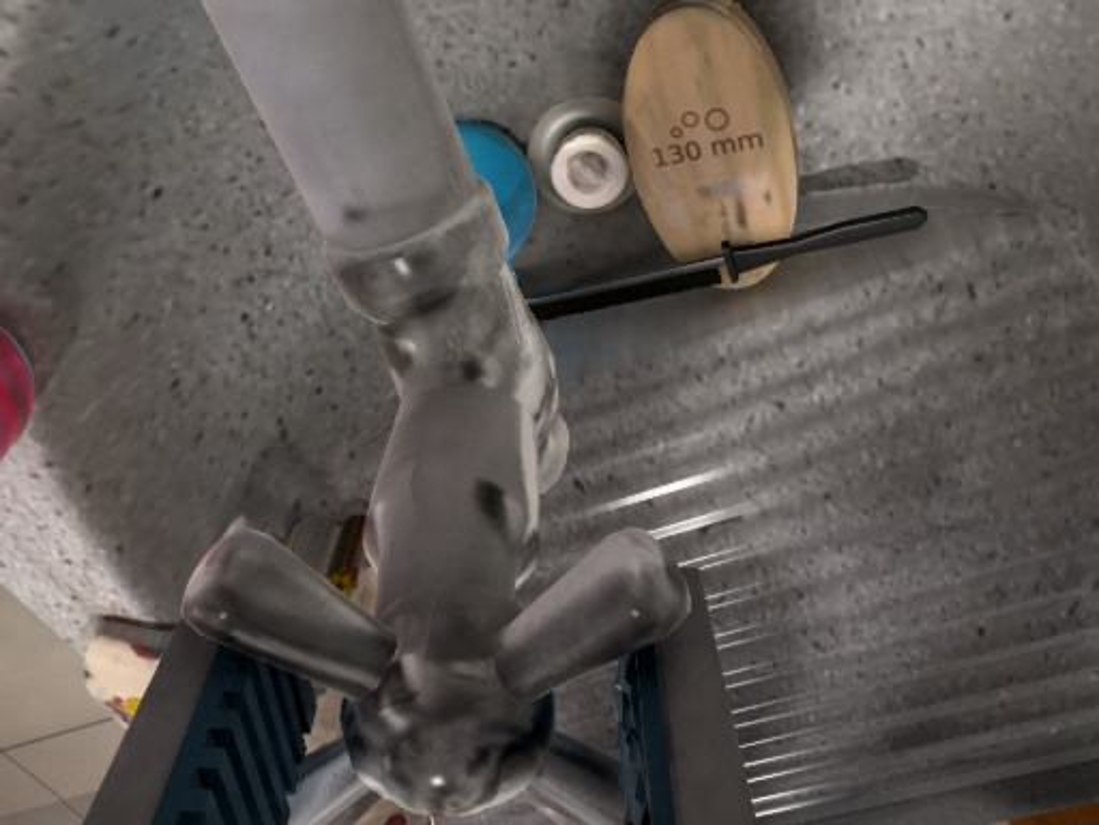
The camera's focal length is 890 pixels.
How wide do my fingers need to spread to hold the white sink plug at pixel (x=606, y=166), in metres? 0.035 metres.
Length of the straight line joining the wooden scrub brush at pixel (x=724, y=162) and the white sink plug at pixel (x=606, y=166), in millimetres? 61 millimetres.
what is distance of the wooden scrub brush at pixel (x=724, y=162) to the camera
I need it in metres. 0.380 metres.
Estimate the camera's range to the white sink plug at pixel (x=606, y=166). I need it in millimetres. 417 millimetres.
